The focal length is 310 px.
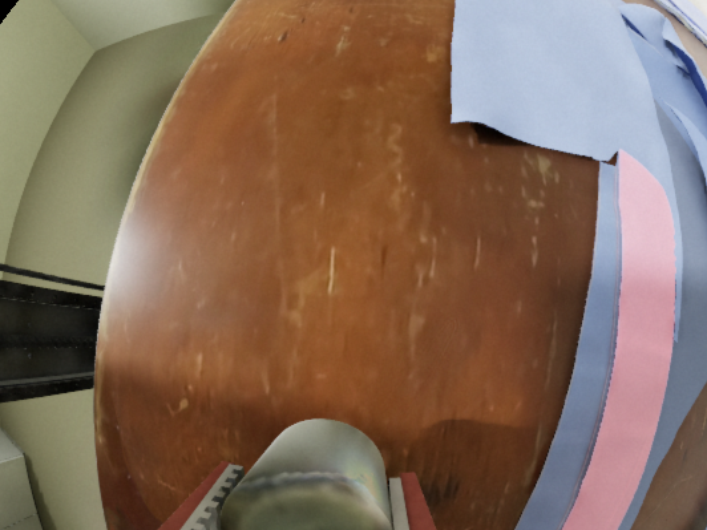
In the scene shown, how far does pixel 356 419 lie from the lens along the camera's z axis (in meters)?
0.118

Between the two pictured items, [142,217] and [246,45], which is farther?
[246,45]

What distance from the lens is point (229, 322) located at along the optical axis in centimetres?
12.9

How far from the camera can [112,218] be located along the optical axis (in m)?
1.049

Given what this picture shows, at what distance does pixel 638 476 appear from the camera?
0.095 m

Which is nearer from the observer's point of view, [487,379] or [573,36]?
[487,379]

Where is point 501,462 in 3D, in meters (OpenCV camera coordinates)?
(0.067, 0.090, 0.110)

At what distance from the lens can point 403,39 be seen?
0.158m

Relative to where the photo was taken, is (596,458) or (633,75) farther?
(633,75)

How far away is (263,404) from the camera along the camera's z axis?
0.121 meters

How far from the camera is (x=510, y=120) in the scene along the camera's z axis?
137 mm

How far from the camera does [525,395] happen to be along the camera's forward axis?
116 millimetres

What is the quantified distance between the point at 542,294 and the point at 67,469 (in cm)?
197.7

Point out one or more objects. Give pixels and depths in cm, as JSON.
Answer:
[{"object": "pink strip", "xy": [641, 187], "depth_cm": 12.9}, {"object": "blue fabric", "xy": [560, 472], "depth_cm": 10.4}]

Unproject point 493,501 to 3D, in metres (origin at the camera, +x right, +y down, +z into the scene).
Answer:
(0.066, 0.111, 0.106)

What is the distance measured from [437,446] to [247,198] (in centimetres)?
14.2

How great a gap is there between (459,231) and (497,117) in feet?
0.219

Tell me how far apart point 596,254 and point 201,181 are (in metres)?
0.206
